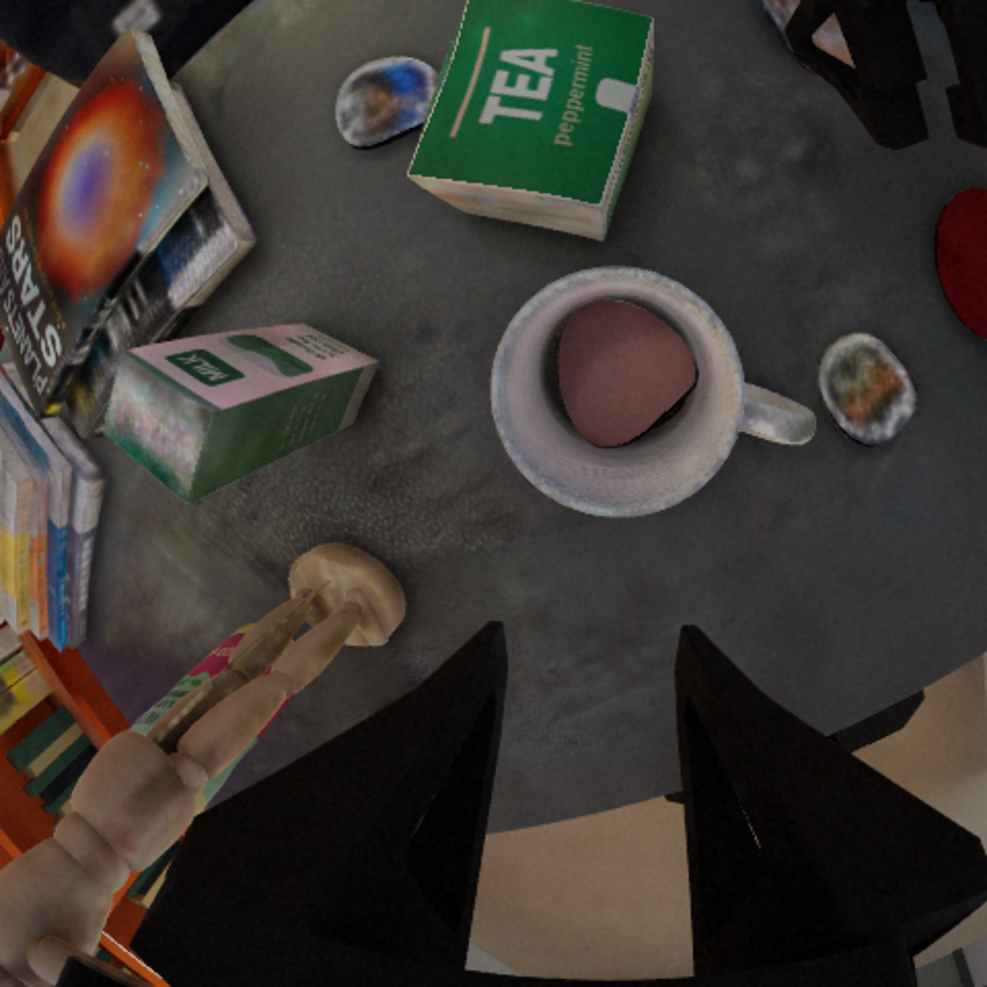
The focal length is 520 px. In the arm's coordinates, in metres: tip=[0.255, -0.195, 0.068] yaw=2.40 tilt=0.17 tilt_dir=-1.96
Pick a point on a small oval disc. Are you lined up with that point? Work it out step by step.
Small oval disc: at (883, 391)
Going straight down, the gripper lands at: (613, 460)
Error right in the image ≈ 0.138 m
Error up in the image ≈ 0.041 m
Image right, in the arm's axes = (cos(yaw), sin(yaw)) = (cos(2.40), sin(2.40)) = (-0.737, 0.675)
Image up, in the arm's axes = (-sin(yaw), cos(yaw)) = (-0.675, -0.737)
Move = error right × image right + error up × image up = 0.138 × (-0.737, 0.675) + 0.041 × (-0.675, -0.737) = (-0.129, 0.063) m
Target = tip + move = (0.255, -0.195) + (-0.129, 0.063) = (0.126, -0.132) m
Length of the move = √((-0.129)² + 0.063²) = 0.144 m
Lined up (within 0.02 m)? 0.144 ≥ 0.02, so no
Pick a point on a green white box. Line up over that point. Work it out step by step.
Green white box: at (562, 110)
Going straight down, the gripper lands at: (613, 460)
Error right in the image ≈ -0.015 m
Error up in the image ≈ 0.142 m
Image right, in the arm's axes = (cos(yaw), sin(yaw)) = (cos(2.40), sin(2.40)) = (-0.737, 0.675)
Image up, in the arm's axes = (-sin(yaw), cos(yaw)) = (-0.675, -0.737)
Move = error right × image right + error up × image up = -0.015 × (-0.737, 0.675) + 0.142 × (-0.675, -0.737) = (-0.085, -0.115) m
Target = tip + move = (0.255, -0.195) + (-0.085, -0.115) = (0.170, -0.310) m
Length of the move = √((-0.085)² + (-0.115)²) = 0.143 m
Lined up already (within 0.02 m)? 0.143 ≥ 0.02, so no
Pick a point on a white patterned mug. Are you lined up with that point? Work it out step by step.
White patterned mug: at (718, 422)
Going straight down, the gripper lands at: (613, 460)
Error right in the image ≈ 0.037 m
Error up in the image ≈ 0.034 m
Image right, in the arm's axes = (cos(yaw), sin(yaw)) = (cos(2.40), sin(2.40)) = (-0.737, 0.675)
Image up, in the arm's axes = (-sin(yaw), cos(yaw)) = (-0.675, -0.737)
Move = error right × image right + error up × image up = 0.037 × (-0.737, 0.675) + 0.034 × (-0.675, -0.737) = (-0.050, 0.000) m
Target = tip + move = (0.255, -0.195) + (-0.050, 0.000) = (0.205, -0.195) m
Length of the move = √((-0.050)² + 0.000²) = 0.050 m
Lined up (within 0.02 m)? 0.050 ≥ 0.02, so no
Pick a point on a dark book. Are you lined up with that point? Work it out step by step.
Dark book: at (85, 177)
Going straight down, the gripper lands at: (613, 460)
Error right in the image ≈ -0.315 m
Error up in the image ≈ 0.196 m
Image right, in the arm's axes = (cos(yaw), sin(yaw)) = (cos(2.40), sin(2.40)) = (-0.737, 0.675)
Image up, in the arm's axes = (-sin(yaw), cos(yaw)) = (-0.675, -0.737)
Move = error right × image right + error up × image up = -0.315 × (-0.737, 0.675) + 0.196 × (-0.675, -0.737) = (0.100, -0.357) m
Target = tip + move = (0.255, -0.195) + (0.100, -0.357) = (0.355, -0.552) m
Length of the move = √(0.100² + (-0.357)²) = 0.371 m
Lined up (within 0.02 m)? 0.371 ≥ 0.02, so no
